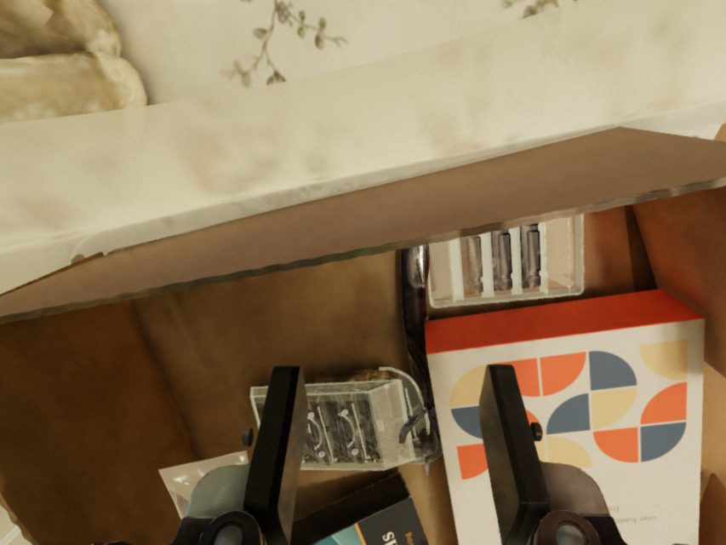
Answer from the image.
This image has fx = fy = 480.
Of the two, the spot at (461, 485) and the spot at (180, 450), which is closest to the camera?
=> spot at (461, 485)
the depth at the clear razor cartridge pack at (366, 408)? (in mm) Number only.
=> 237
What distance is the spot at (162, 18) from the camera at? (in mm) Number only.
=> 202
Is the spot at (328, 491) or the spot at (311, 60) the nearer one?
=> spot at (311, 60)
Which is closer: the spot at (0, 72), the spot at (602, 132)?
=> spot at (0, 72)
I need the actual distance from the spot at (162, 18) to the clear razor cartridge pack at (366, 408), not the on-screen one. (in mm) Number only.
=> 197
